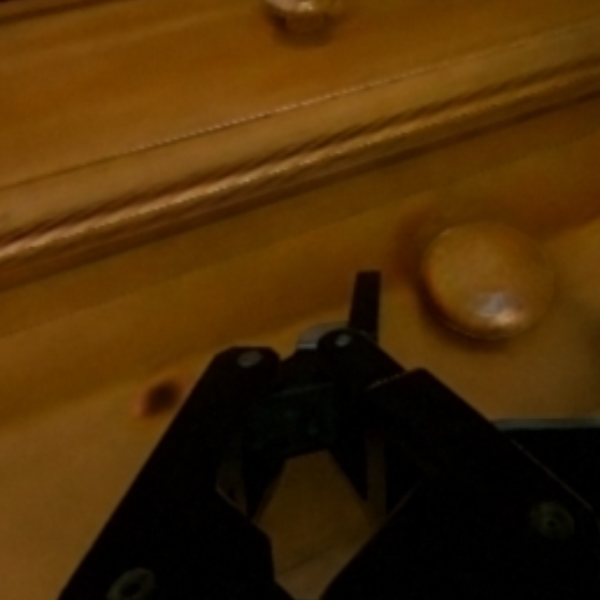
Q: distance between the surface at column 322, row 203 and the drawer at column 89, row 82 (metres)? Around 0.173 m
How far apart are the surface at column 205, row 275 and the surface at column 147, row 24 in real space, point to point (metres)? Around 0.214 m
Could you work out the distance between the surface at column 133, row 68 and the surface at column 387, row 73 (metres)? Around 0.145 m
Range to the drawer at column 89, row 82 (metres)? Around 0.312 m
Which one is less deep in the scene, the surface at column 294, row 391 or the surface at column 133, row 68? The surface at column 294, row 391
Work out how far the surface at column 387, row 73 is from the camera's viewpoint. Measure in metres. Around 0.284 m
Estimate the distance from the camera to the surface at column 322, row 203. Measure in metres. Around 0.228 m
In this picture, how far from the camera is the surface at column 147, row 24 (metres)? Around 0.336 m
